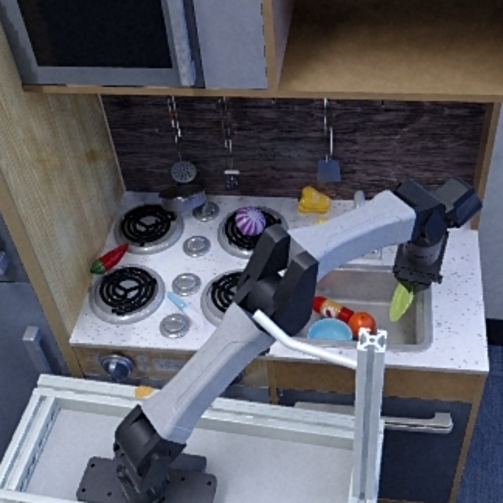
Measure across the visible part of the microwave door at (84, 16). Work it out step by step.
Physical size ≈ 26.9 cm
Edges: (0, 17), (195, 16)
Size in the image = √((195 - 0)² + (17 - 16)²) = 195 px
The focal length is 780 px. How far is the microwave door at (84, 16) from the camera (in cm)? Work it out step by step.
Depth = focal length · physical size / size in the image = 780 · 26.9 / 195 = 107.6 cm
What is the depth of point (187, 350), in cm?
132.6
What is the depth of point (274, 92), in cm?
107.5
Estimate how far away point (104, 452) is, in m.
1.220
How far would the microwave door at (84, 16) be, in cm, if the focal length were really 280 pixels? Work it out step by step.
Depth = focal length · physical size / size in the image = 280 · 26.9 / 195 = 38.6 cm
